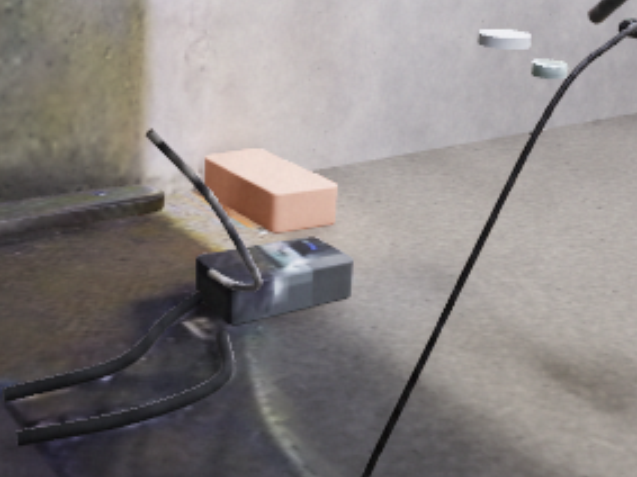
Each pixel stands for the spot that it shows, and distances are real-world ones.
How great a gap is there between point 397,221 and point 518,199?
23.8 centimetres

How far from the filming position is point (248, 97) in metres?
1.444

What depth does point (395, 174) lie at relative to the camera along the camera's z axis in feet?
5.112

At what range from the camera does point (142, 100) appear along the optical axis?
4.411 feet

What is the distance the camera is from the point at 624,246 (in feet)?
4.242

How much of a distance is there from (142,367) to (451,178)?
2.488ft

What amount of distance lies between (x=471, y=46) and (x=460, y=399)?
0.939m

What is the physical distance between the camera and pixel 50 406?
0.877 meters

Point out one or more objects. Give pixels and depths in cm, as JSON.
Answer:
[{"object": "peach case", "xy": [293, 190], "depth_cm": 128.0}]

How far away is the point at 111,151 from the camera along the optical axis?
134.3 centimetres

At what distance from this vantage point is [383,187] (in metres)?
1.490

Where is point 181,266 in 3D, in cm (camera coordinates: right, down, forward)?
(-17.1, 3.4, 117.6)

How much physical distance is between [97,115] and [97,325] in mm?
398

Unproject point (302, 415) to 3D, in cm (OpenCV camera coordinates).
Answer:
(-1.4, 16.4, 87.4)

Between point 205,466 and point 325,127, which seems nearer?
point 205,466

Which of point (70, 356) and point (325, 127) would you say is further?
point (325, 127)

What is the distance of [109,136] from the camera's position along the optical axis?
52.48 inches
